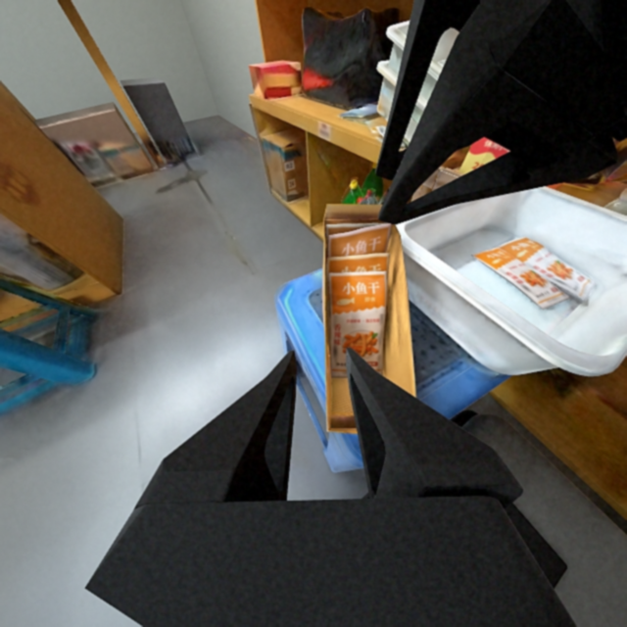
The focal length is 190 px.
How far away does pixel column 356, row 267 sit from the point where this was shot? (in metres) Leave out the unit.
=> 0.203
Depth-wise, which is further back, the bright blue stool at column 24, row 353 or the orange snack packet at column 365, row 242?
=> bright blue stool
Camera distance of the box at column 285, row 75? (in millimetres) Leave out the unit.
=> 887
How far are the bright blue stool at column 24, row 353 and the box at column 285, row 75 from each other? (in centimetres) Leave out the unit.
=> 146.1
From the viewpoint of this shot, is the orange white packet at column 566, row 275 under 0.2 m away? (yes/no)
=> No
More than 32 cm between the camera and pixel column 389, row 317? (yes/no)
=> No
